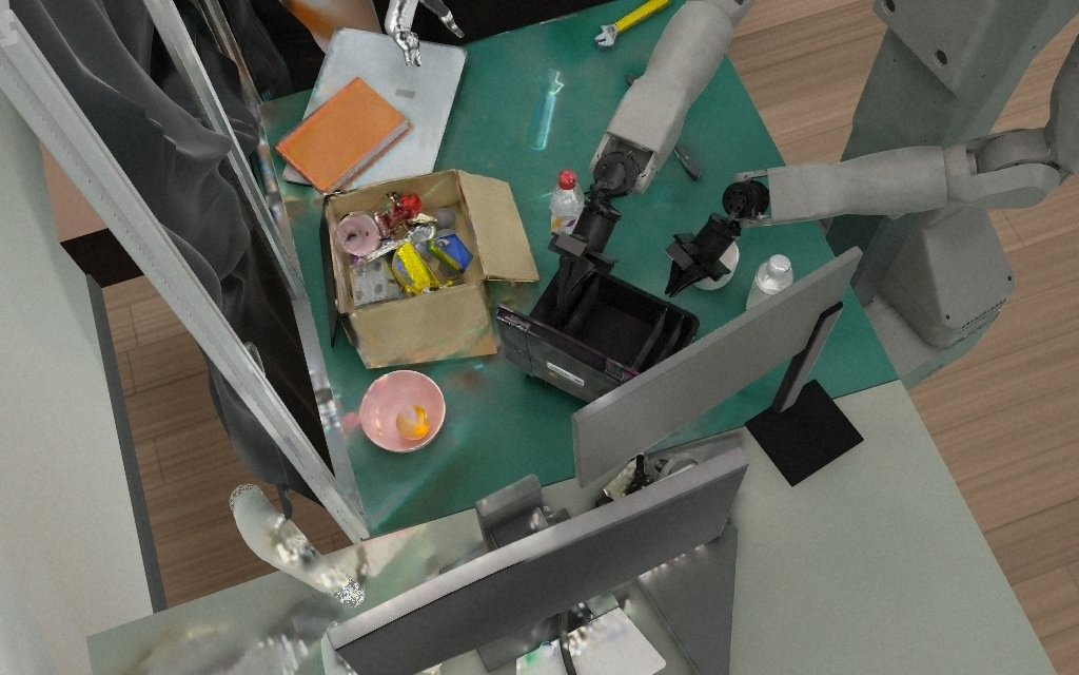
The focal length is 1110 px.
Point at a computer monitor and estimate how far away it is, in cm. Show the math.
Position in the image: (531, 558)
Edges: (343, 659), (743, 452)
Apparent span = √((743 − 343)² + (659 − 452)²) = 450 px
True span ≈ 60.3 cm
Distance from the camera = focal length × true span ÷ apparent span = 1110 × 60.3 ÷ 450 = 148.7 cm
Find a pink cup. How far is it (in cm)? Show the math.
Position in the image: (360, 244)
Edges: (334, 233), (379, 233)
Apparent span = 379 − 334 = 45 px
True span ≈ 8.3 cm
Distance from the camera = focal length × true span ÷ apparent span = 1110 × 8.3 ÷ 45 = 204.7 cm
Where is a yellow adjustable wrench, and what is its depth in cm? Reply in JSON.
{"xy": [613, 32], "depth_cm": 234.2}
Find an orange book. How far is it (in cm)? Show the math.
Position in the image: (369, 123)
Edges: (297, 172), (385, 100)
Apparent span = √((385 − 297)² + (172 − 100)²) = 114 px
True span ≈ 23.3 cm
Distance from the camera = focal length × true span ÷ apparent span = 1110 × 23.3 ÷ 114 = 226.9 cm
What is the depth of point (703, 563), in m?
1.82
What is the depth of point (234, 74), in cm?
212.3
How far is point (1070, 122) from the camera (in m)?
1.61
